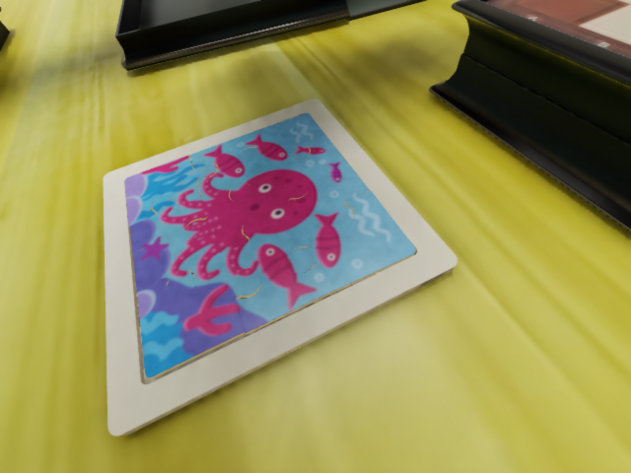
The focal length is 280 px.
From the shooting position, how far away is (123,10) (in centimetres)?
19.9

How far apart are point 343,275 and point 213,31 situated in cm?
19.4

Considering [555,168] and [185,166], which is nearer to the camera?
[555,168]

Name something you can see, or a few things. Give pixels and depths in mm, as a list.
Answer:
- puzzle tray (366, 296): 85 mm

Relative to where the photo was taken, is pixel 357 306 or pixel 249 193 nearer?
pixel 357 306

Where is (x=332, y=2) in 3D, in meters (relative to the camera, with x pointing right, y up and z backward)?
(0.012, 0.163, -0.193)

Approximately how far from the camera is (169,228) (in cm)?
10.8

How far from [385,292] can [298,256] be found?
3.1 centimetres

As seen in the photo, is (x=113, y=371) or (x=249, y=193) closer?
(x=113, y=371)

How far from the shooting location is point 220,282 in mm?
93

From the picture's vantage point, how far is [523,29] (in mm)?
96

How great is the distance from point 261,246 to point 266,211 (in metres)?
0.02

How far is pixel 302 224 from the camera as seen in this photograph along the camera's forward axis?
10.2 centimetres

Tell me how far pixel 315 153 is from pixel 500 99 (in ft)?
0.27

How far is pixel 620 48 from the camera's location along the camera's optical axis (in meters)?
0.09

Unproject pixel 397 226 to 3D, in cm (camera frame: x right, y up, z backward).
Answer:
(2.9, 0.4, -9.8)

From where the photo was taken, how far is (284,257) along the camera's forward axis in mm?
96

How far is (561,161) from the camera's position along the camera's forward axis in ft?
0.34
